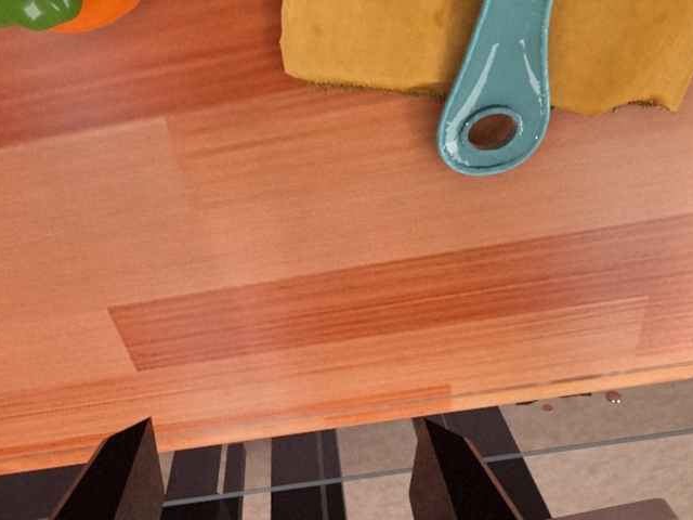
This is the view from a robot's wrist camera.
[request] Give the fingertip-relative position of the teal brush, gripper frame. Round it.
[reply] Go 5 centimetres right, 8 centimetres up and 6 centimetres forward.
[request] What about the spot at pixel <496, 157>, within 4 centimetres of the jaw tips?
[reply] no
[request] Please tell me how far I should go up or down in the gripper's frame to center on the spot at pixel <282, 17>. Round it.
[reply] The up/down move of the end effector in its own frame that lines it up with the spot at pixel <282, 17> is 8 centimetres up.
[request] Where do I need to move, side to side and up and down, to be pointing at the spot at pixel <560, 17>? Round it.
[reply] It needs 7 centimetres right and 8 centimetres up.
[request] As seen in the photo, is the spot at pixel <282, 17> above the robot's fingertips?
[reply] Yes.
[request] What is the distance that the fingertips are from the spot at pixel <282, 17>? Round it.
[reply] The fingertips are 11 centimetres from the spot at pixel <282, 17>.
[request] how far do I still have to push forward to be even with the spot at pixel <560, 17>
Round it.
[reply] About 7 centimetres, forward only.
